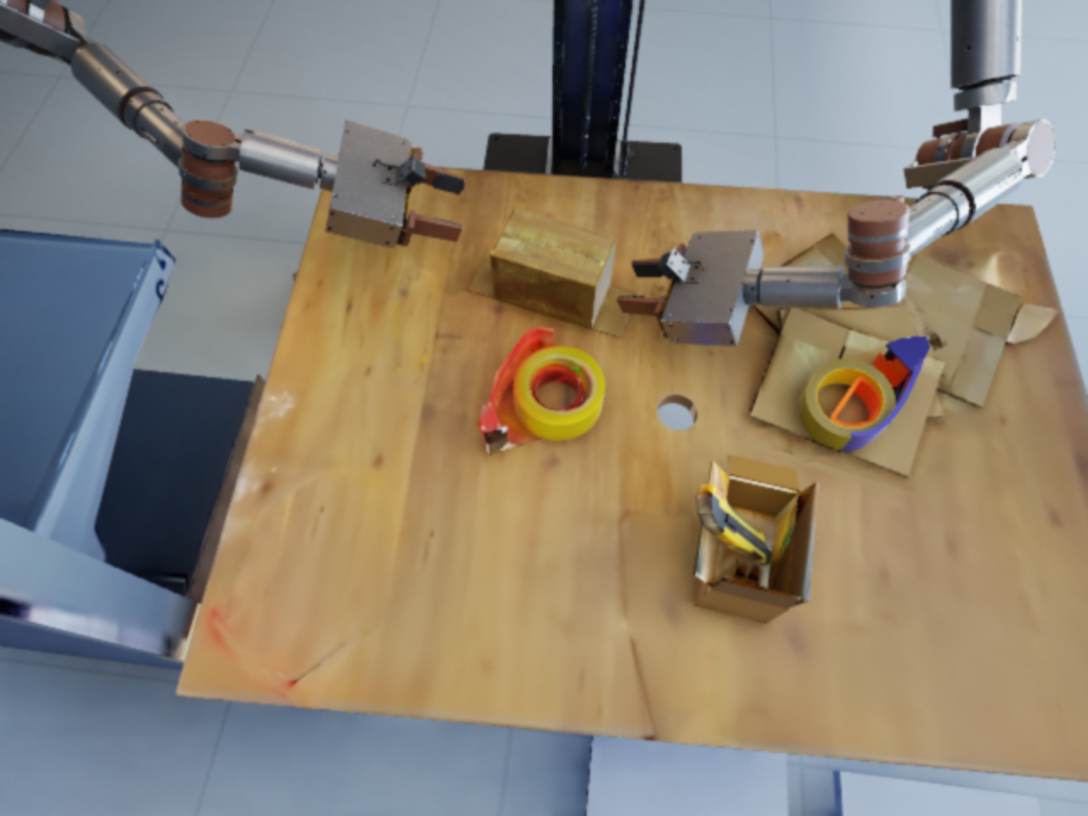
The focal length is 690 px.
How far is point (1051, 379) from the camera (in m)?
0.910
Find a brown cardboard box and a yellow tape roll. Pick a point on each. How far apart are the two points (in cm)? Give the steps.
Brown cardboard box: at (556, 255), depth: about 87.7 cm
Yellow tape roll: at (541, 357), depth: about 87.0 cm
Difference across the image: about 13.1 cm
Depth difference = 87.7 - 87.0 = 0.7 cm
Distance = sqrt(difference across the image^2 + depth difference^2) = sqrt(13.1^2 + 0.7^2) = 13.1 cm
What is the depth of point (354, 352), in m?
0.930
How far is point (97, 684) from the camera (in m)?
1.481
